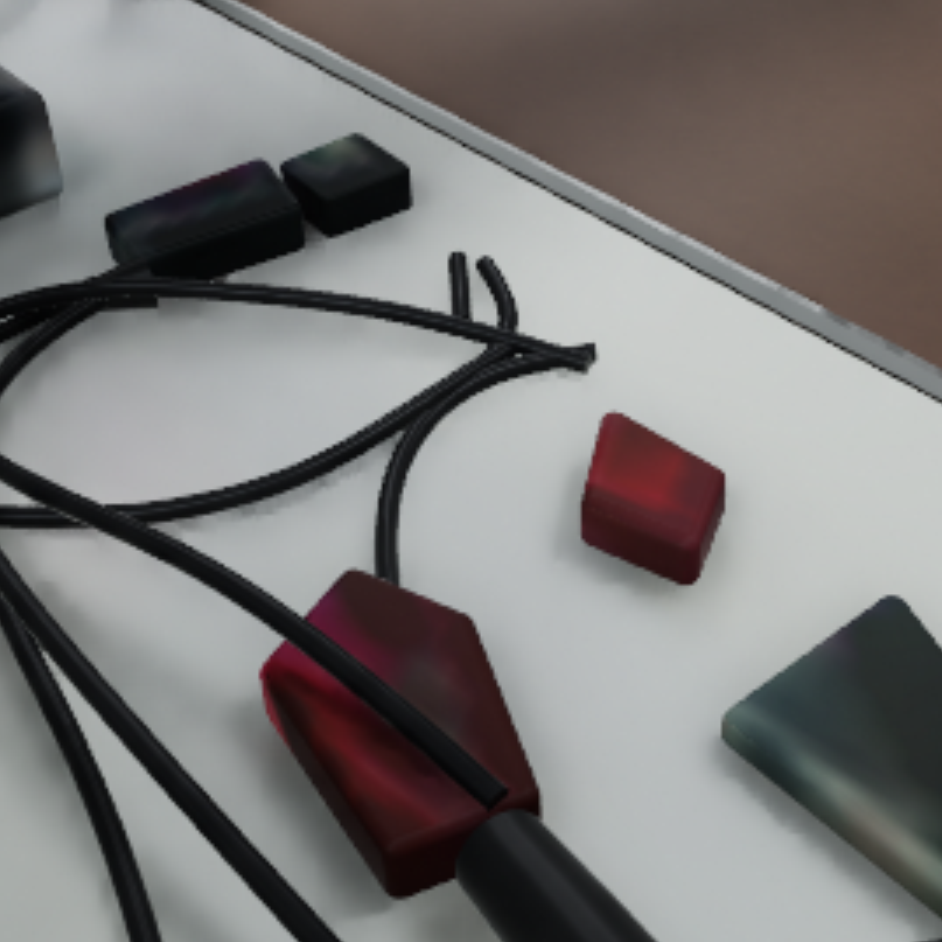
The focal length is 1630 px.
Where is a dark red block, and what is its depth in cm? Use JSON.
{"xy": [653, 478], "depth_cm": 31.6}
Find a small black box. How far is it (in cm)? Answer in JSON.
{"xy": [320, 183], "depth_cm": 41.9}
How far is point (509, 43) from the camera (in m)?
0.504
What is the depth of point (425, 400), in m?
0.350
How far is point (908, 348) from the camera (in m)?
0.361
